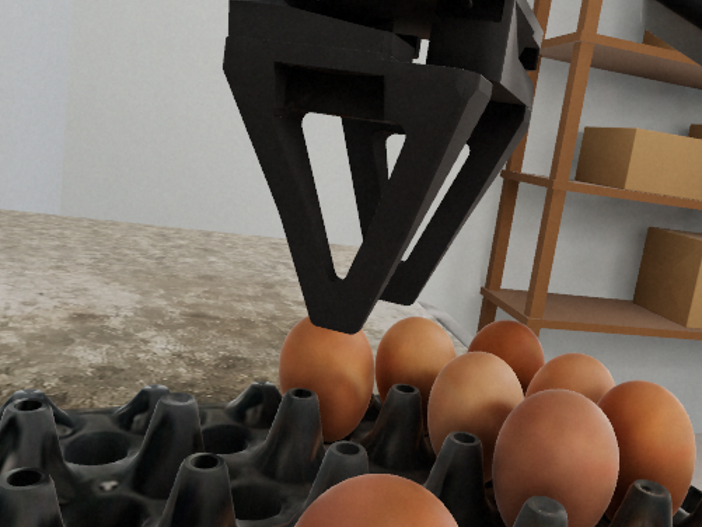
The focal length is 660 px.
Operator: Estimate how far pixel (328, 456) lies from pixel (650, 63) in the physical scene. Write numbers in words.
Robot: two hundred centimetres
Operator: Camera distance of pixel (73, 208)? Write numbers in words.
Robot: one hundred ninety-six centimetres
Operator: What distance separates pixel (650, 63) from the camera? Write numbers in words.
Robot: one hundred eighty-seven centimetres
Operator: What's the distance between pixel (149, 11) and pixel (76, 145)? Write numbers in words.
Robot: forty-two centimetres
